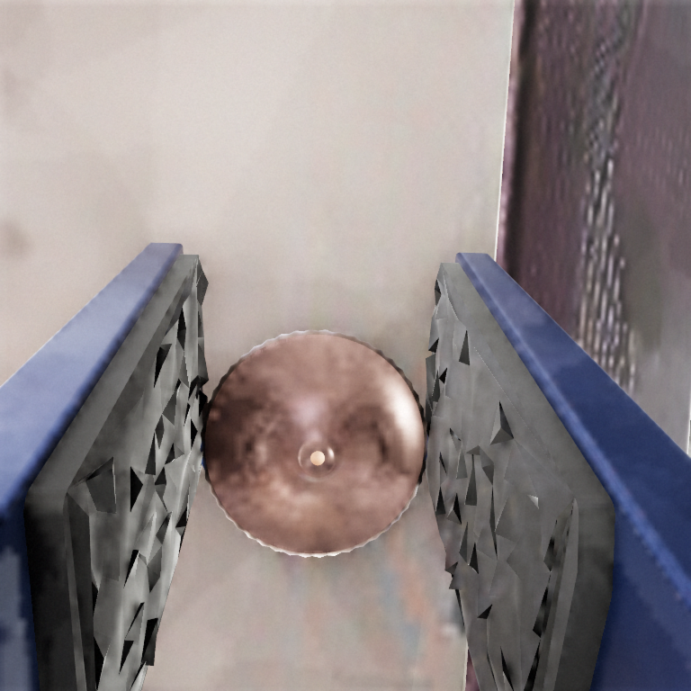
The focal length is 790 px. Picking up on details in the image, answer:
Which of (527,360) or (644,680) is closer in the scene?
(644,680)

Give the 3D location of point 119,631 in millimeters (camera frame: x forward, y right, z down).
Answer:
(51, -15, 18)

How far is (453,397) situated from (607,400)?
2.4 centimetres

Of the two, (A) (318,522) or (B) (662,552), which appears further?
(A) (318,522)

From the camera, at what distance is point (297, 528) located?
87 millimetres

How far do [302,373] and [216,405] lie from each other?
0.010 m

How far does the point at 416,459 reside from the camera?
0.089 m

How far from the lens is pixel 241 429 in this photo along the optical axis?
0.086m

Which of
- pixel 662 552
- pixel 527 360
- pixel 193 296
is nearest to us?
pixel 662 552

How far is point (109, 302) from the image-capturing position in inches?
2.62

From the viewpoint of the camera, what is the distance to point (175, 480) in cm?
7.3

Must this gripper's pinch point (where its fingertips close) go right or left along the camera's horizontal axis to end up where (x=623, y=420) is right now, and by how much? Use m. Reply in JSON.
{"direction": "right", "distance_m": 0.021}

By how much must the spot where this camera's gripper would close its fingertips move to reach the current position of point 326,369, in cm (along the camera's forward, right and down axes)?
(-0.5, 0.1, 0.1)

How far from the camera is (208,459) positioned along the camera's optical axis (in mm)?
87

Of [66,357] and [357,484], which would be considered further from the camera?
[357,484]

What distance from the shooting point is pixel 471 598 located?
65 millimetres

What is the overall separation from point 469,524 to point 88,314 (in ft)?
0.119

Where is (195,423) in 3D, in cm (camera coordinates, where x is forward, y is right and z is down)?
(8.4, -1.6, 0.8)

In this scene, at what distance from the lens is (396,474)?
0.289 ft

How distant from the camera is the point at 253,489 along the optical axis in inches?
3.41

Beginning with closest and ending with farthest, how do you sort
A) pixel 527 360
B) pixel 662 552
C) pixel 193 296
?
pixel 662 552 → pixel 527 360 → pixel 193 296

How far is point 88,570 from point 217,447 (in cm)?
4.5

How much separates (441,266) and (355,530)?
0.101 ft

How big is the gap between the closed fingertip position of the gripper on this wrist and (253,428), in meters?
0.012

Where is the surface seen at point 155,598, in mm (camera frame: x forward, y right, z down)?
(63, -15, 20)
